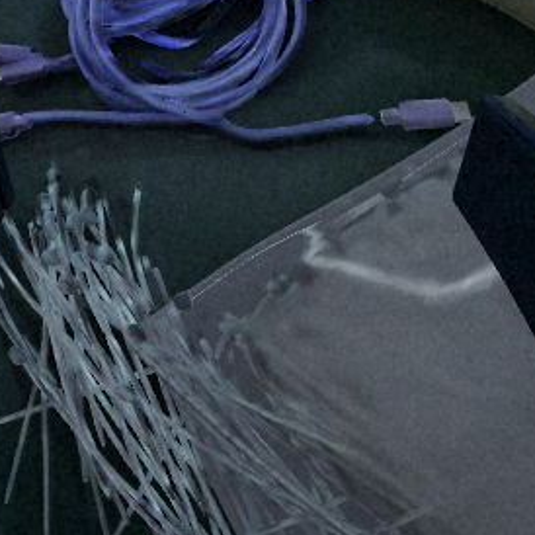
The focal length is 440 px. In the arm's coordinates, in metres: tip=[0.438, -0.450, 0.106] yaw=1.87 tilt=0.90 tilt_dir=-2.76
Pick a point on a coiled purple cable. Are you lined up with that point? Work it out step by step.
Coiled purple cable: at (135, 90)
Where the gripper would land if lowered vertically: (252, 227)
Offset right in the picture ≈ -0.037 m
Offset up in the picture ≈ 0.045 m
Picture right, in the arm's axes = (cos(yaw), sin(yaw)) = (cos(1.87), sin(1.87)) = (-0.295, 0.956)
Picture up, in the arm's axes = (-sin(yaw), cos(yaw)) = (-0.956, -0.295)
Move = offset right * picture right + offset up * picture up = -0.037 * (-0.295, 0.956) + 0.045 * (-0.956, -0.295) = (-0.032, -0.049) m
Target = tip + move = (0.438, -0.450) + (-0.032, -0.049) = (0.406, -0.499) m
Distance to move = sqrt((-0.032)^2 + (-0.049)^2) = 0.059 m
Lined up (within 0.02 m)? 0.059 >= 0.02, so no
